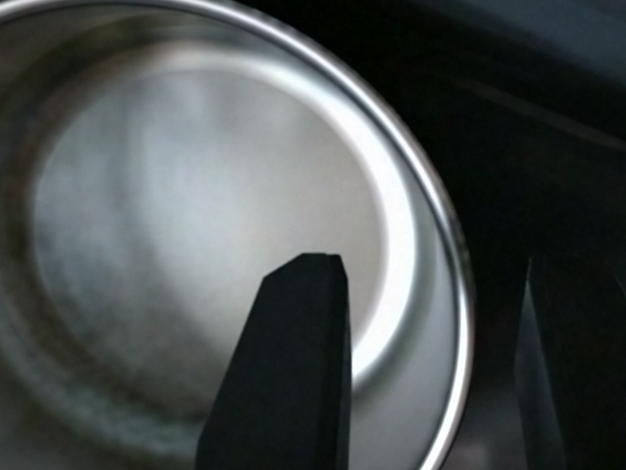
the spot at (x=480, y=407) forward distance from tips along the gripper's pointing direction:
3.0 centimetres
the spot at (x=480, y=407) sideways correction:
Right: 1.5 centimetres
the spot at (x=174, y=436) left-right offset from the jaws:
Left: 6.0 centimetres
